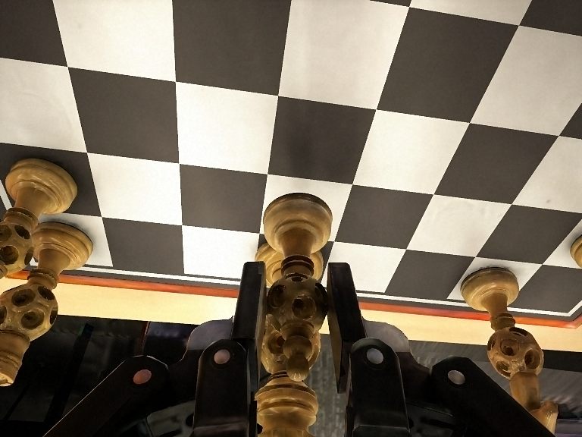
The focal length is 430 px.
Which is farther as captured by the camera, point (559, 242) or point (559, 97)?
point (559, 242)

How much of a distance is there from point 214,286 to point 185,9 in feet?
0.515

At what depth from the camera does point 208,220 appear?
21.8 cm

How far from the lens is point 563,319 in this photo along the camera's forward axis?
0.923 feet

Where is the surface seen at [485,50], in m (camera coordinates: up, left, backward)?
(0.060, -0.070, -0.156)

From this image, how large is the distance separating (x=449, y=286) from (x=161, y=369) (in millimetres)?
198

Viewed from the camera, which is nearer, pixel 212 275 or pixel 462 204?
pixel 462 204

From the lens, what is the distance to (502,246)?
0.231 metres

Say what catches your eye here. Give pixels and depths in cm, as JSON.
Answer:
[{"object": "light pawn", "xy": [55, 196], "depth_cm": 19.1}]

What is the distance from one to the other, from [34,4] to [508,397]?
0.596ft

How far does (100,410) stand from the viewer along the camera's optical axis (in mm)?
94

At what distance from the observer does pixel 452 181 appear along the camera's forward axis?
7.86 inches

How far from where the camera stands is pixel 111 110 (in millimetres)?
174

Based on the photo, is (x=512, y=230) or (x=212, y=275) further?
(x=212, y=275)

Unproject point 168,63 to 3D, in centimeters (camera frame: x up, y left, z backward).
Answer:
(5.7, 4.5, -16.0)

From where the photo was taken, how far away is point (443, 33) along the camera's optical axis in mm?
152

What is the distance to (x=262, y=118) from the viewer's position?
17.7 cm

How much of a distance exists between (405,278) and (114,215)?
0.162 metres
